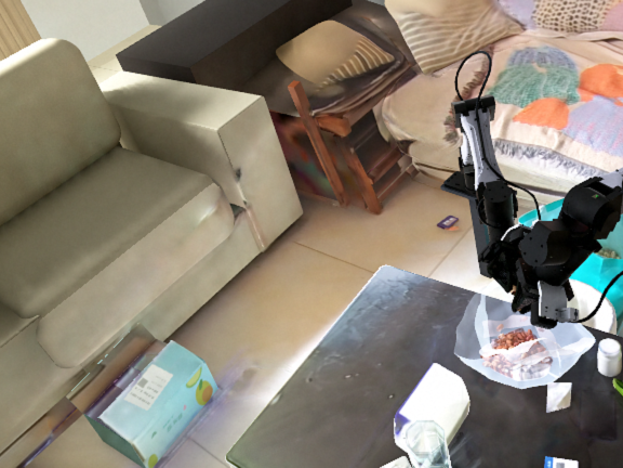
the camera and the striped seat cushion at (313, 48) less than 3.2 m apart?
Answer: yes
distance from the striped seat cushion at (313, 48) to the blue fruit carton at (185, 380) (m)?
Answer: 1.34
which is deeper the clear drinking glass at (419, 434) or the blue fruit carton at (185, 380)
Answer: blue fruit carton
What's the depth of the spot at (128, 367) in this frame (m)?
Answer: 1.99
How far does the camera sit from the spot at (407, 10) (m)?
Answer: 2.45
How far back from the lens is the spot at (24, 116) (m)?
Answer: 2.20
Which lies at a shorter distance from the camera: the spot at (76, 61) or the spot at (575, 466)?
Answer: spot at (575, 466)
